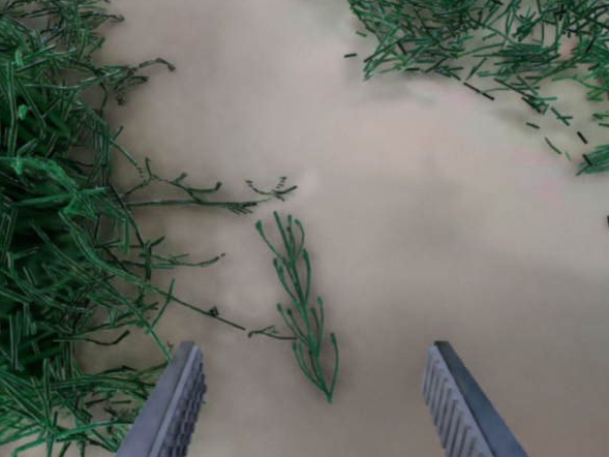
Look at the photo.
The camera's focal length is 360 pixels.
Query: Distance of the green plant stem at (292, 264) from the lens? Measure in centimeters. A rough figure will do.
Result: 21 centimeters
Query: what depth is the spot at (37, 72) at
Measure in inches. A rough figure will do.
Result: 7 inches
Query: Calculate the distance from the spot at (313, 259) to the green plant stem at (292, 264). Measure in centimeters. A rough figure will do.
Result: 2 centimeters
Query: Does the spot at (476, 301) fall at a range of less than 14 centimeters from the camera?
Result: no
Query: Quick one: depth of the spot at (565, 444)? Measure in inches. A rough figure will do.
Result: 9 inches
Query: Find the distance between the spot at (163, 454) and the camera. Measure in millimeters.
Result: 93 millimeters
